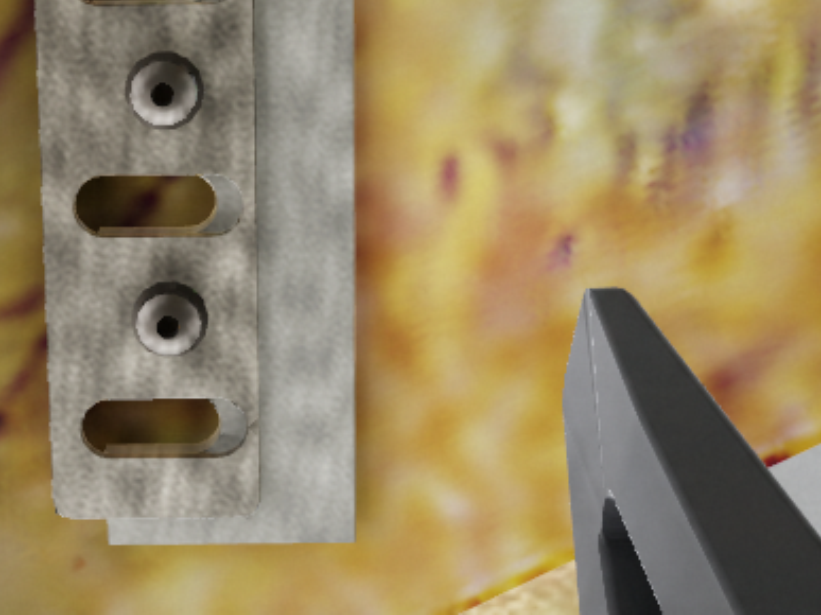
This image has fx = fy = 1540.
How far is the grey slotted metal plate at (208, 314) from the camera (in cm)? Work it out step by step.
Actual size ≈ 3.5 cm
Edge pixels: (42, 188), (353, 187)
Apparent size = √((353 − 42)² + (188 − 187)²) = 311 px
Depth = focal length × actual size / apparent size = 1540 × 3.5 / 311 = 17.3 cm
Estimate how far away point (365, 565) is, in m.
0.18
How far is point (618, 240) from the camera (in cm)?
17.7
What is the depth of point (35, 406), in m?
0.18
